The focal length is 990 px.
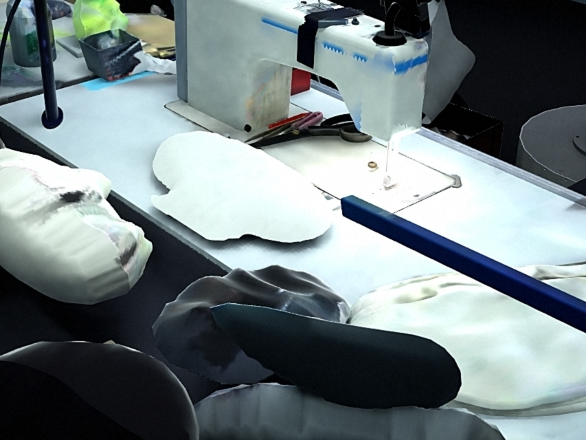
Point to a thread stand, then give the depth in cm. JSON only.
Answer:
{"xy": [53, 119], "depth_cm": 163.8}

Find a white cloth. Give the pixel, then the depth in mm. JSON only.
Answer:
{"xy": [278, 203], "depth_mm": 1335}

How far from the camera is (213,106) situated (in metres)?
1.66

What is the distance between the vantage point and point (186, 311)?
42.57 inches

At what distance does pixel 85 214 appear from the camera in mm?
1182

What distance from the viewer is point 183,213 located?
1344 millimetres

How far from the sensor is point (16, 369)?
793mm

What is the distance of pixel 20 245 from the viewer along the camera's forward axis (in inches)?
45.73

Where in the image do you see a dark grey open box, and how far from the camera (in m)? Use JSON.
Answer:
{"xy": [117, 49], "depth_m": 1.796}

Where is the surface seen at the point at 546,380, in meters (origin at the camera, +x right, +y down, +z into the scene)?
(0.269, 0.170, 1.056)

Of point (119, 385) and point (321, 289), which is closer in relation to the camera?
point (119, 385)

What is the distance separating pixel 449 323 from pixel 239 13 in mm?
639

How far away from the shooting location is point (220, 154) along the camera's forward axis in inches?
56.89

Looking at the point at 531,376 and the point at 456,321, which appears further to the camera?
the point at 456,321

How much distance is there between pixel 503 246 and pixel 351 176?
27.5 cm

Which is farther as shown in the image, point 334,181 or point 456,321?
point 334,181

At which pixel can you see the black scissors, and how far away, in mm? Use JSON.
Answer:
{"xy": [356, 135], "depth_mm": 1588}

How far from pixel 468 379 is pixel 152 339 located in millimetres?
441

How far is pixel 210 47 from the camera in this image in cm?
161.4

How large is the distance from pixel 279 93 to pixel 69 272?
1.993ft

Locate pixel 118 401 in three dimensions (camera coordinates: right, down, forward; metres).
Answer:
(-0.136, 0.141, 0.770)
